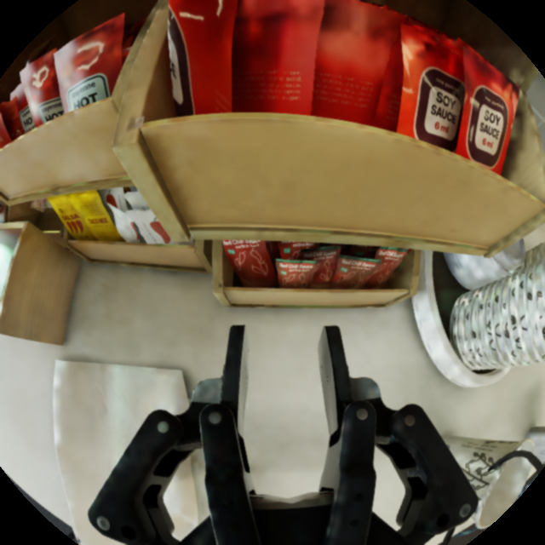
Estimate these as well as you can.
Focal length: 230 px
(1) the soy sauce sachet @ (x=484, y=140) vs the spot at (x=110, y=391), which is further away
1) the spot at (x=110, y=391)
2) the soy sauce sachet @ (x=484, y=140)
Solution: 1)
(2) So how much further back is the chili sachet @ (x=290, y=270) than the spot at (x=229, y=362), then?
1) 7 centimetres
2) 2 centimetres
3) 4 centimetres
Solution: 1)
(3) Tell me which of the spot at (x=399, y=239) and the pepper sachet @ (x=120, y=218) is more distant from the lens.
1) the pepper sachet @ (x=120, y=218)
2) the spot at (x=399, y=239)
Solution: 1)
(4) What's the spatial distance between the chili sachet @ (x=290, y=270) and the pepper sachet @ (x=120, y=218)?
1) 13 centimetres
2) 19 centimetres
Solution: 1)
